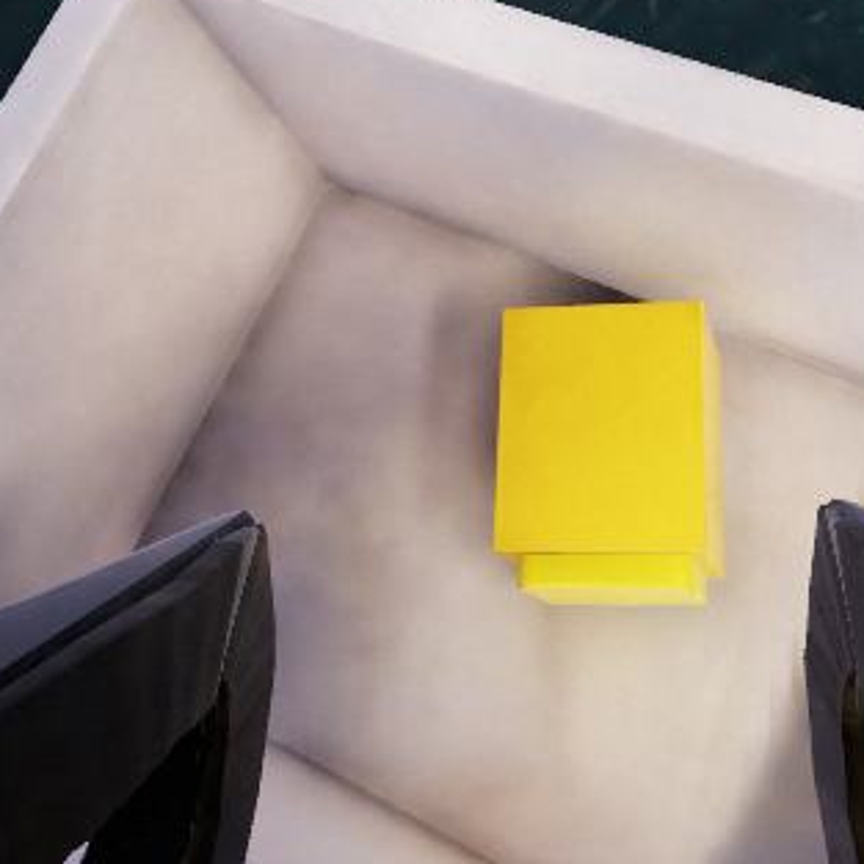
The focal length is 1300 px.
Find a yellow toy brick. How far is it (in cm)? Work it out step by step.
Location: (625, 409)
Edge pixels: (608, 304), (608, 604)
Size in pixels = 604 - 304 = 300 px
Real size ≈ 4.7 cm
Depth = focal length * real size / size in pixels = 1300 * 4.7 / 300 = 20.4 cm
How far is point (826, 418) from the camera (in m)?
0.222
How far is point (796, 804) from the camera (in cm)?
20.3
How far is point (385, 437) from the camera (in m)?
0.238
